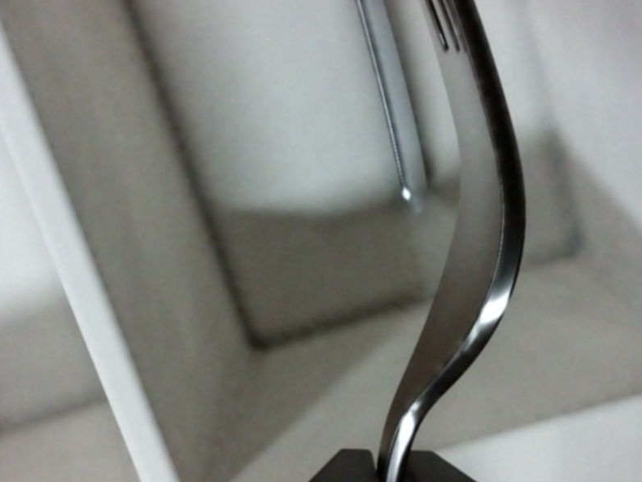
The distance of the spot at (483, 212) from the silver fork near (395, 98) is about 6.9 cm.
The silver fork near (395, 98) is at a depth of 15.6 cm.
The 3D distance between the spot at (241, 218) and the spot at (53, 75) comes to 5.5 cm.
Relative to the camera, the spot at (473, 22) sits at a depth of 7.2 cm.
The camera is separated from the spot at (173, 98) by 17.1 cm.
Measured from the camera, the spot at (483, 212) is 9.1 cm away.
